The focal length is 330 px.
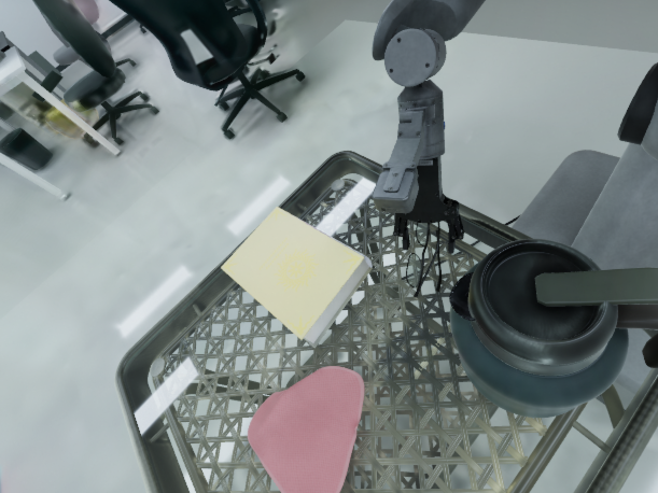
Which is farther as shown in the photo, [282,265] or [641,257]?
[641,257]

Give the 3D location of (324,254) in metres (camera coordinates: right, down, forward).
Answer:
(-0.001, 0.009, 0.547)

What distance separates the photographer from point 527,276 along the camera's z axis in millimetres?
256

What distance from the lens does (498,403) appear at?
0.34 meters

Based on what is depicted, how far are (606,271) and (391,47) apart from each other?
298 millimetres

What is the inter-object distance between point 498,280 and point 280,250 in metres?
0.39

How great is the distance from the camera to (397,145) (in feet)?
1.23

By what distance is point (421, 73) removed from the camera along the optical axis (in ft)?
1.15

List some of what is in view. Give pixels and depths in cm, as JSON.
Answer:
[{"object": "pale yellow book", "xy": [278, 265], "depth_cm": 57.1}, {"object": "black framed eyeglasses", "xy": [423, 227], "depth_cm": 52.9}, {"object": "pink cloth", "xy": [325, 402], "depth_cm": 45.1}]

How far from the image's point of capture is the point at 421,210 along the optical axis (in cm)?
47.0

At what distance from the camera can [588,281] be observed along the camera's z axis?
22.6cm

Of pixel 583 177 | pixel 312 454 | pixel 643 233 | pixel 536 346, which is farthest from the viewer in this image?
pixel 583 177

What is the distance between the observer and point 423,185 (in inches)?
17.69

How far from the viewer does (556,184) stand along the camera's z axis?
2.916 ft

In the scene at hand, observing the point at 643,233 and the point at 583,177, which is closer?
the point at 643,233

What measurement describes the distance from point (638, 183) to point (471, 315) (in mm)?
614

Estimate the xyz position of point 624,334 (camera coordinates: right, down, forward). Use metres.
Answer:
(0.233, 0.067, 0.250)

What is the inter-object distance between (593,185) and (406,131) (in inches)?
31.02
